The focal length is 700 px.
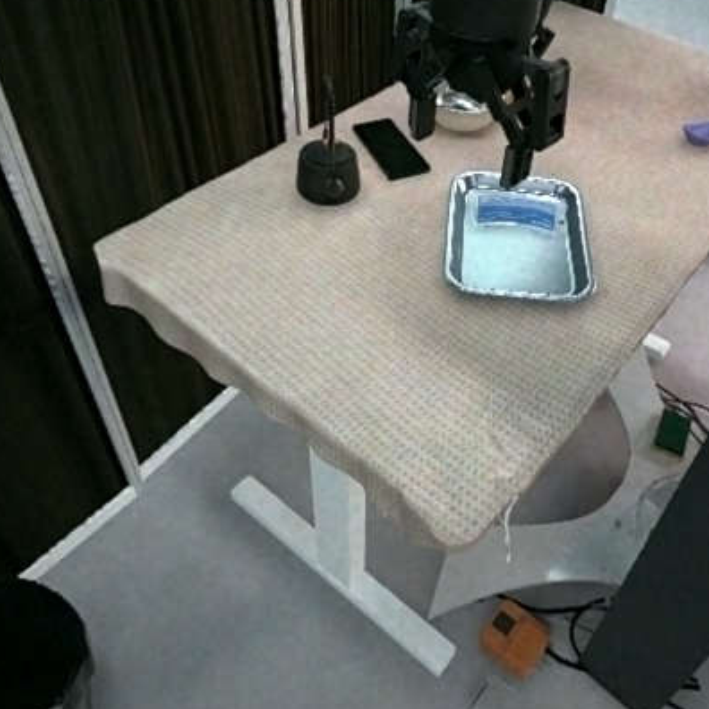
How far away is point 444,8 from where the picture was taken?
0.42m

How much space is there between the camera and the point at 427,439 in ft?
2.38

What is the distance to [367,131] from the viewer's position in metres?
1.10

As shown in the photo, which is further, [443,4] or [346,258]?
[346,258]

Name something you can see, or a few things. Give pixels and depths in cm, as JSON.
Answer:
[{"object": "steel tray", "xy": [487, 256], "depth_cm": 90.9}, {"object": "dark green block", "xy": [670, 425], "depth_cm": 145.5}, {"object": "black smartphone", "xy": [401, 160], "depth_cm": 104.7}, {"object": "orange box", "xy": [525, 640], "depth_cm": 126.4}, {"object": "black teapot", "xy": [341, 183], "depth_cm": 95.1}]

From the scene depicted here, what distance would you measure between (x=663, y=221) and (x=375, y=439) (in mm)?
558

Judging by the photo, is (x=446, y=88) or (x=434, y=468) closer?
(x=434, y=468)

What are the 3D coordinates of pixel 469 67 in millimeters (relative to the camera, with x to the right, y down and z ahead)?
(79, -197, 458)

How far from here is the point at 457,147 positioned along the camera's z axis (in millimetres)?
1088

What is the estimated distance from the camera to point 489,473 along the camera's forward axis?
69.9 cm

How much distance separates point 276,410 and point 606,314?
41.1cm

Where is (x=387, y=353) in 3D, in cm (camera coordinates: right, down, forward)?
(3.9, -0.2, 80.2)

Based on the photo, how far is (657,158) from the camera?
1.07 meters

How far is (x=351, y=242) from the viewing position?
36.66 inches

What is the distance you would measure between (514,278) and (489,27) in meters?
0.49

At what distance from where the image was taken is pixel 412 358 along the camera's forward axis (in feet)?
2.61

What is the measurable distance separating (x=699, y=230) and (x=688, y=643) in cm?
58.2

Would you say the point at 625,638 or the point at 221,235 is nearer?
the point at 221,235
